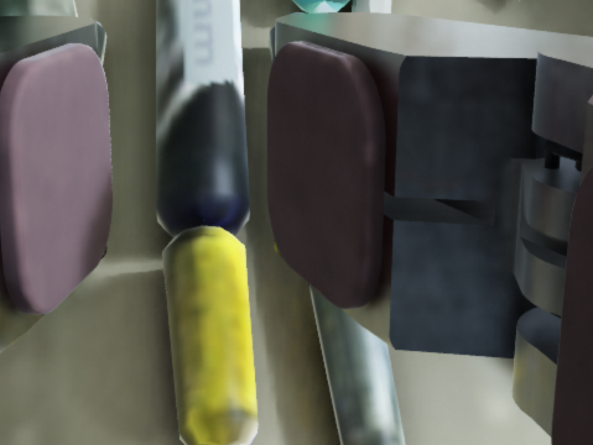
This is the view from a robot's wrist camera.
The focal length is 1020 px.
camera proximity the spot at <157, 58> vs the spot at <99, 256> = The spot at <99, 256>.
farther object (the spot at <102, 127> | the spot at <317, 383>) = The spot at <317, 383>.
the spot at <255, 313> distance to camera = 18 centimeters.
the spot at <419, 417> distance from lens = 17 centimeters.
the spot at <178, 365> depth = 16 centimeters.
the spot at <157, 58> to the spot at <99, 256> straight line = 7 centimeters.
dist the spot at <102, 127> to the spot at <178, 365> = 5 centimeters.
